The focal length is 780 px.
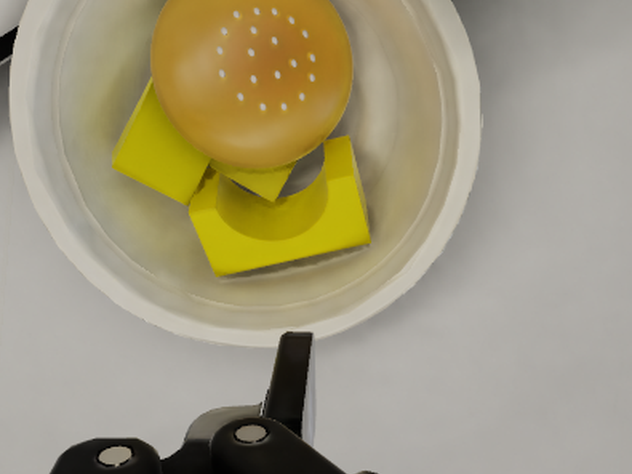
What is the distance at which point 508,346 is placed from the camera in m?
0.337

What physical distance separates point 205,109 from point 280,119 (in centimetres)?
2.6

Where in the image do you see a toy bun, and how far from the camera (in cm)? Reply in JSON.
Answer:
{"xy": [274, 74], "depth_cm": 27.6}

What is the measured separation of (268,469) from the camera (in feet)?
0.343

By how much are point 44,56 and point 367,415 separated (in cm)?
19.8

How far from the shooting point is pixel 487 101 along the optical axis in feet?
1.023

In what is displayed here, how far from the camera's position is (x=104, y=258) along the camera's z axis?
279 mm

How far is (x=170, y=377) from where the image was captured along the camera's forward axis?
1.152ft

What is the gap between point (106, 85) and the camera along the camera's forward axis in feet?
0.980

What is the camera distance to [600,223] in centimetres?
32.1

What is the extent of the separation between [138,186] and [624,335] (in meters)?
0.214

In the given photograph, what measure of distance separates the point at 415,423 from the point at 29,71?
0.213 m

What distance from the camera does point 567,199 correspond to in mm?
319

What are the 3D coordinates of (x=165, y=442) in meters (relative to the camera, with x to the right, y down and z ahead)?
(-0.069, 0.095, 0.360)

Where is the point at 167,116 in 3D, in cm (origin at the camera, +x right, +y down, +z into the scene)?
(-5.2, -4.2, 28.5)

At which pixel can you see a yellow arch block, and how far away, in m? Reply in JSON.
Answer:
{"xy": [226, 208], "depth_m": 0.290}
